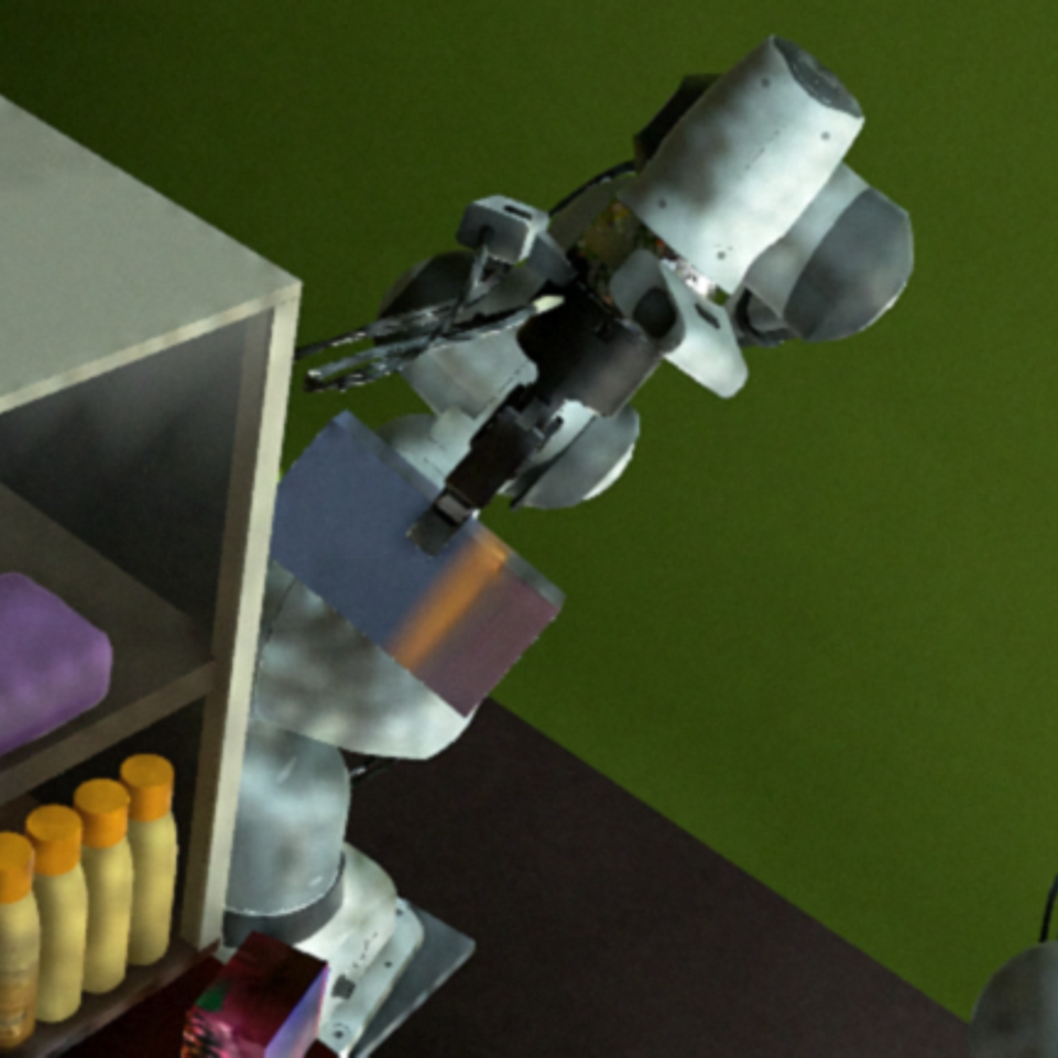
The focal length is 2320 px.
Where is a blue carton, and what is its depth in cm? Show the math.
Pixel: (444, 633)
Edge pixels: (290, 467), (517, 658)
Span in pixels = √((517 − 290)² + (658 − 467)²) = 297 px
Physical span ≈ 17.0 cm
Distance = focal length × physical span / span in pixels = 2320 × 17.0 / 297 = 132.8 cm
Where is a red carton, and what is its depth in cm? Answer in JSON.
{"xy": [268, 1007], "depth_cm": 122.9}
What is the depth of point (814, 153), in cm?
129.2
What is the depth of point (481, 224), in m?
1.263
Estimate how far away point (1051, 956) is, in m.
1.351
